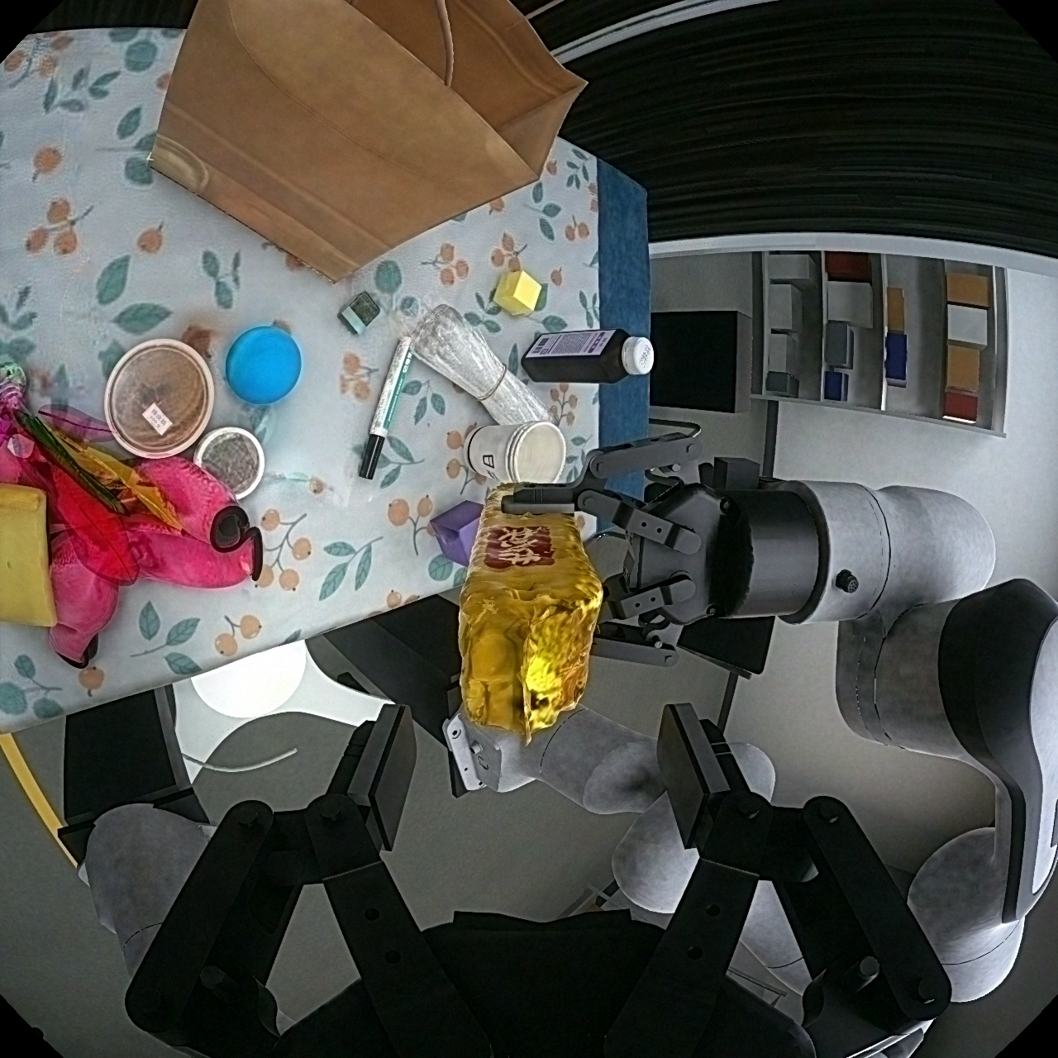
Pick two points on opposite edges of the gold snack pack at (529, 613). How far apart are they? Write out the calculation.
Real size ≈ 4.7 cm
Edges: (459, 600), (595, 627)
Apparent size = sqrt((595 - 459)^2 + (627 - 600)^2) = 139 px
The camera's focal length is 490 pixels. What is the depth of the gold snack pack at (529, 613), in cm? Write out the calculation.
Distance = focal length * real size / apparent size = 490 * 4.7 / 139 = 16.6 cm
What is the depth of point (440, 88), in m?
0.158
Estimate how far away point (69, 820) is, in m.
0.256
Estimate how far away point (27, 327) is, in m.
0.198
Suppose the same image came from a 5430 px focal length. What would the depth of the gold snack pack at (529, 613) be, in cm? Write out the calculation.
Distance = focal length * real size / apparent size = 5430 * 4.7 / 139 = 183.6 cm
